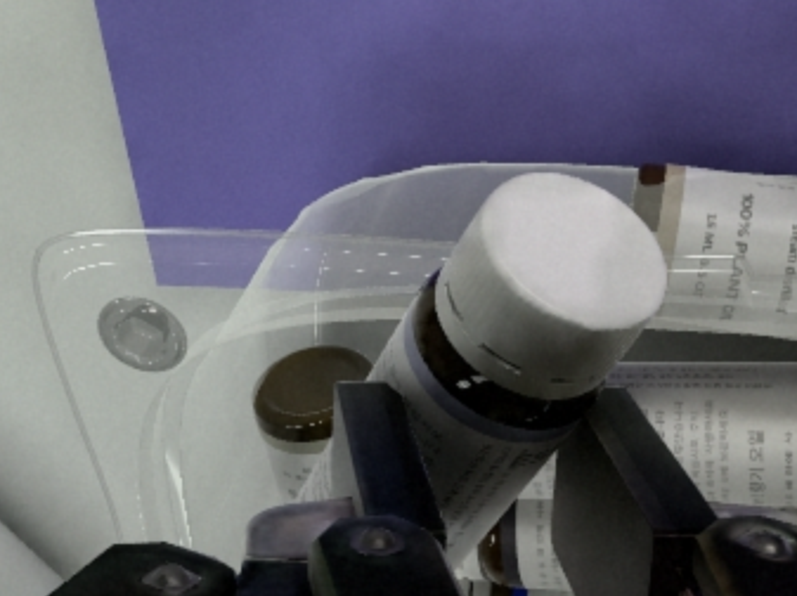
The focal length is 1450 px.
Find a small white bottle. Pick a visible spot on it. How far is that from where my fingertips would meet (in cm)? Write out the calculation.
Where the fingertips would meet: pixel (475, 461), depth ≈ 17.4 cm
Small white bottle: pixel (476, 334), depth ≈ 15.3 cm
Ahead = object depth - fingertip depth = 15.3 - 17.4 = -2.1 cm
Right of the fingertips ≈ -0.4 cm
Down from the fingertips ≈ -1.6 cm
Total distance = sqrt(ahead^2 + right^2 + down^2) = sqrt((-2.1)^2 + (-0.4)^2 + (-1.6)^2) = 2.7 cm
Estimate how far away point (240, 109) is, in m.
0.246
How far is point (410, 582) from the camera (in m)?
0.121
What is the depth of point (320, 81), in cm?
23.9
